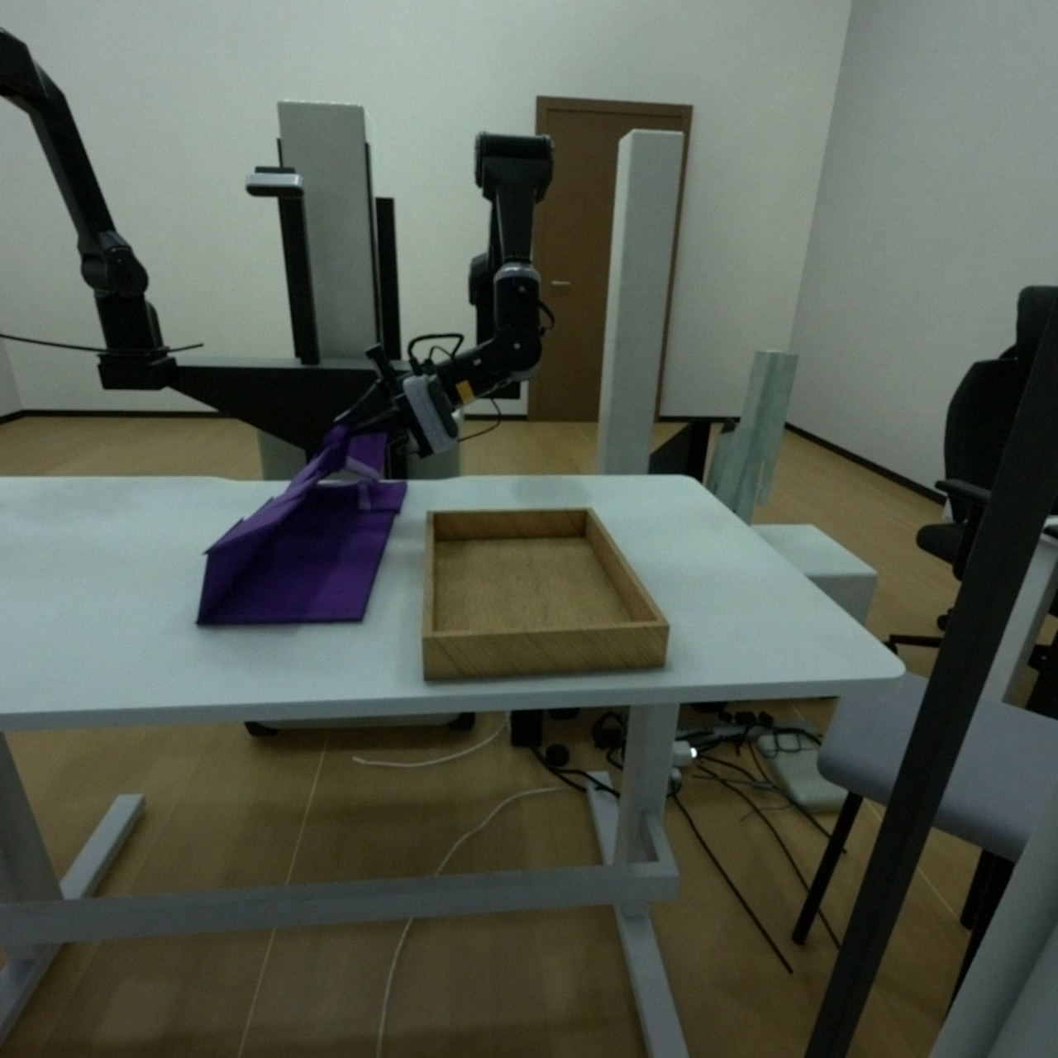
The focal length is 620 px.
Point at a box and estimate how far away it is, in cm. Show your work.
Location: (598, 607)
Edge pixels: (423, 596), (644, 586)
Size in the image = sqrt((644 - 423)^2 + (596 - 586)^2) = 221 px
True size ≈ 21.1 cm
Depth = focal length * true size / size in the image = 620 * 21.1 / 221 = 59.2 cm
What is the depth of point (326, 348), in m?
1.25
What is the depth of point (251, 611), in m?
0.61
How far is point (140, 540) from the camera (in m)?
0.77
